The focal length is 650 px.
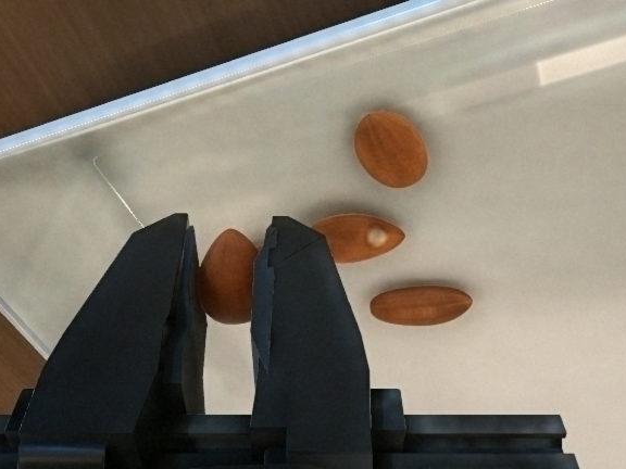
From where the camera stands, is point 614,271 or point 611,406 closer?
point 614,271

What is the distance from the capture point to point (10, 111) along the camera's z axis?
0.444ft

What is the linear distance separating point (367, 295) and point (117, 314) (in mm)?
76

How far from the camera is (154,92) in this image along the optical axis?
0.303ft

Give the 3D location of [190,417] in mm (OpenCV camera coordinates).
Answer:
(-17, 26, 92)

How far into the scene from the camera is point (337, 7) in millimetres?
118

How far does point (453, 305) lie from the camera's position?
0.498 ft

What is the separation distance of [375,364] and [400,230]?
0.160 ft

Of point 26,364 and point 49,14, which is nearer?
point 49,14

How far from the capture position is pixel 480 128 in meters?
0.128

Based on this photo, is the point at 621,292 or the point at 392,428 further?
the point at 621,292

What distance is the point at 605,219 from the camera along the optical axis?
0.460 ft

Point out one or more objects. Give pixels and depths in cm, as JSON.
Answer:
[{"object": "brown almond", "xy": [400, 159], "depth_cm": 12.7}]

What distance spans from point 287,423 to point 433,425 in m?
0.022

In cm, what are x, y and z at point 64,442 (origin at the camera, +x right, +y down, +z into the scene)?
(-3.0, 2.5, 7.9)

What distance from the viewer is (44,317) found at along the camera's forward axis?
129 mm

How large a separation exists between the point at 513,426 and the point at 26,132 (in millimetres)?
83

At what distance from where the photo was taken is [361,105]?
0.127m
